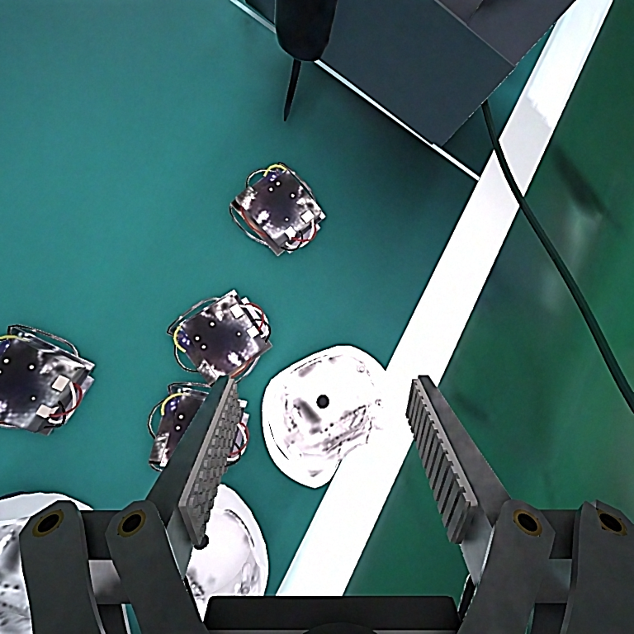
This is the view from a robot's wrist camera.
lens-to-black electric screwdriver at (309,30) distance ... 6 inches
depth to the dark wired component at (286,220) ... 8 inches
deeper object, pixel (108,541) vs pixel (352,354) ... pixel (352,354)
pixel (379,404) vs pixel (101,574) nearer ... pixel (101,574)
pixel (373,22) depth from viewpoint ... 7 inches
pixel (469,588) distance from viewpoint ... 3 inches
